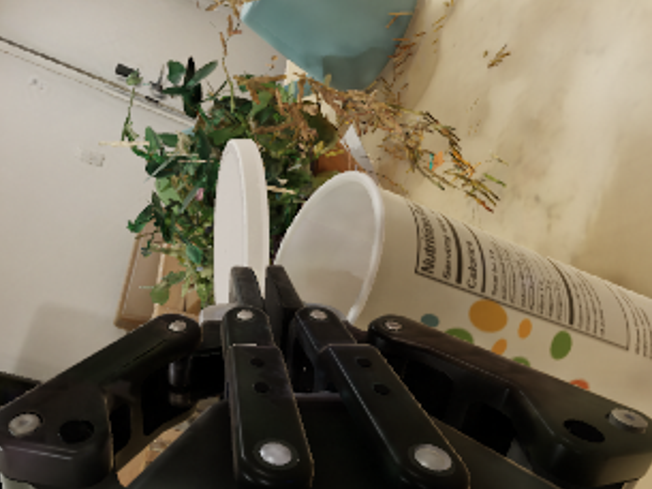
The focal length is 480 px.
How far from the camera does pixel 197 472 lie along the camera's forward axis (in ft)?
0.244

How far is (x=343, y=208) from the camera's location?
245mm

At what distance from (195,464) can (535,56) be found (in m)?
0.423

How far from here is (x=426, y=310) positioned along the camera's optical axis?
7.48 inches

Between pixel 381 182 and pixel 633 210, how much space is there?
256 millimetres

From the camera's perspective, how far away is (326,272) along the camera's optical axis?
10.38 inches

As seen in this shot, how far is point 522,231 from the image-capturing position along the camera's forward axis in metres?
0.371

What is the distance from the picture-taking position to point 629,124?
34.1 cm

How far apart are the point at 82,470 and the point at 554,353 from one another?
194 mm

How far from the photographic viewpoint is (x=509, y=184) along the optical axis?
397 millimetres

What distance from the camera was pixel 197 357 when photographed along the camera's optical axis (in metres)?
0.114

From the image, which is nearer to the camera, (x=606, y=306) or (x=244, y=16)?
(x=606, y=306)

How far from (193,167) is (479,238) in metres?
0.172

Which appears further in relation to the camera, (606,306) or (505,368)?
(606,306)

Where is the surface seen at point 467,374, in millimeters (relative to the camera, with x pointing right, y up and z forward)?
(29, -30, 119)

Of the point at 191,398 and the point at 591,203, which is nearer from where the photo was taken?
the point at 191,398

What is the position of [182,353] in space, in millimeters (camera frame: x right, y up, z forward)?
(-35, -27, 110)
